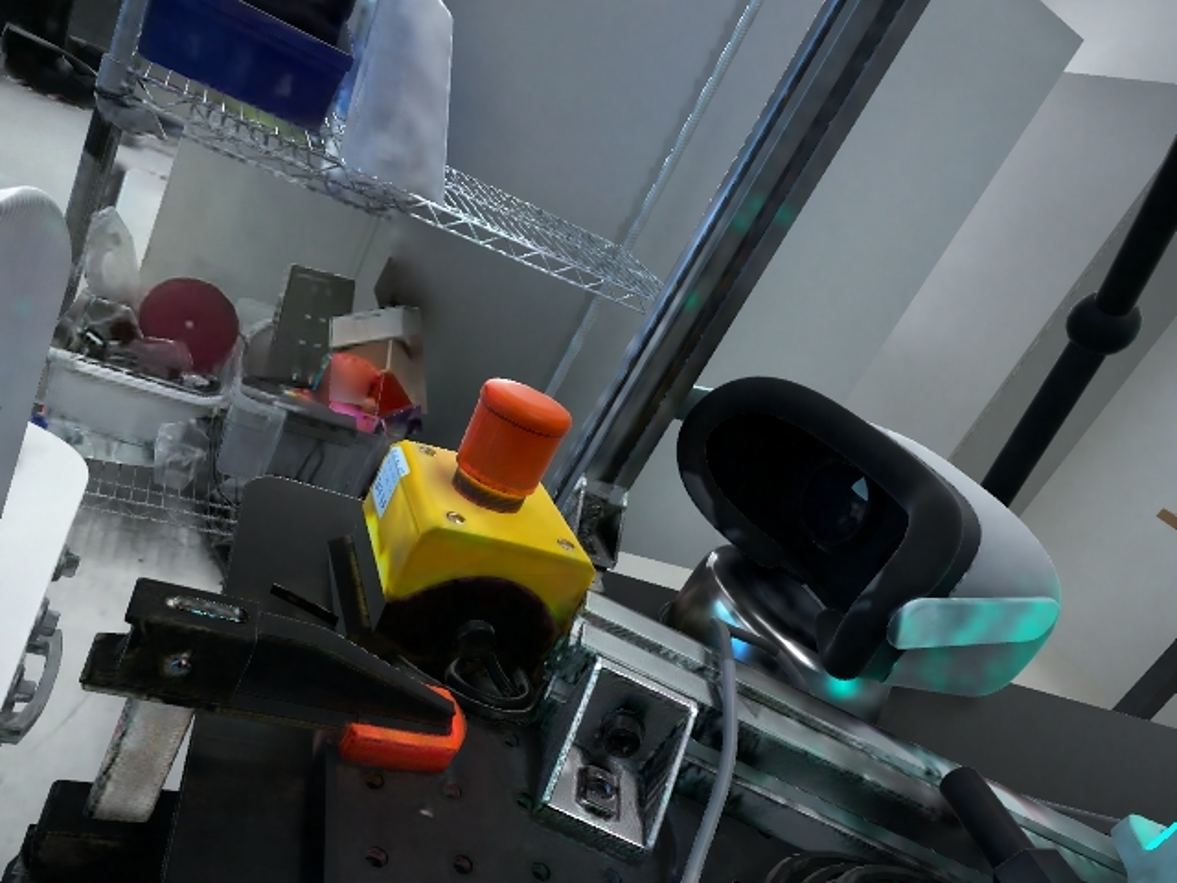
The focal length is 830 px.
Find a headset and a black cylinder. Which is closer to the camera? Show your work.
Headset: pixel (815, 517), depth ~ 44.6 cm
Black cylinder: pixel (990, 823), depth ~ 28.7 cm
Compare the depths: 28.7 < 44.6
Closer to the camera: black cylinder
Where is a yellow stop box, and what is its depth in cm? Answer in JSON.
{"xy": [466, 576], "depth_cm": 30.4}
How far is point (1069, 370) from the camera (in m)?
0.486
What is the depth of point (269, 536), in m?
0.345
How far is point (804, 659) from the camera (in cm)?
37.4
